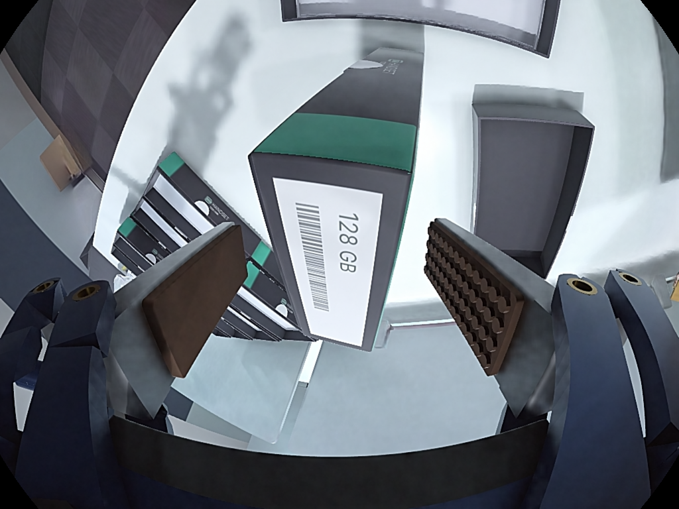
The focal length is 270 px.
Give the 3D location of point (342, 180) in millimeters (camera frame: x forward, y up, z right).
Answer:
(58, 16, 1)

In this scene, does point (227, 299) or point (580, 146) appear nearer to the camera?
point (227, 299)

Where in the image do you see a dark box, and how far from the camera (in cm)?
(349, 149), 5.7 cm

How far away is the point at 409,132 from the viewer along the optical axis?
0.206 feet

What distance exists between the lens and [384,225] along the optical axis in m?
0.064

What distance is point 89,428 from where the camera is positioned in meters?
0.012

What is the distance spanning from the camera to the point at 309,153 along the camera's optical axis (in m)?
0.056

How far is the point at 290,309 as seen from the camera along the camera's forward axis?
454 mm

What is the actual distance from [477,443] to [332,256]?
0.065 metres

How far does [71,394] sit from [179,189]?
0.389m

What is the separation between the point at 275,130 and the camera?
65 millimetres

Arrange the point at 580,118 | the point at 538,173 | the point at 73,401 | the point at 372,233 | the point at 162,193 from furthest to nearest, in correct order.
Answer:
the point at 162,193
the point at 538,173
the point at 580,118
the point at 372,233
the point at 73,401

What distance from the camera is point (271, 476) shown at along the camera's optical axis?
0.016 m

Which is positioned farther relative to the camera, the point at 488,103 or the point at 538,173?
the point at 538,173

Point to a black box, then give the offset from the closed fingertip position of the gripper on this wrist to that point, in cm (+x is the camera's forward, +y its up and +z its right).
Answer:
(147, 256), offset (35.0, -0.8, -38.3)

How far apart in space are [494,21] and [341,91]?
16.4cm

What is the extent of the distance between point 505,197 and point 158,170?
436mm

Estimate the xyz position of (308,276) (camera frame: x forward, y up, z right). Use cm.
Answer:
(9.2, -0.8, -1.0)

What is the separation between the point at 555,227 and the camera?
236 millimetres
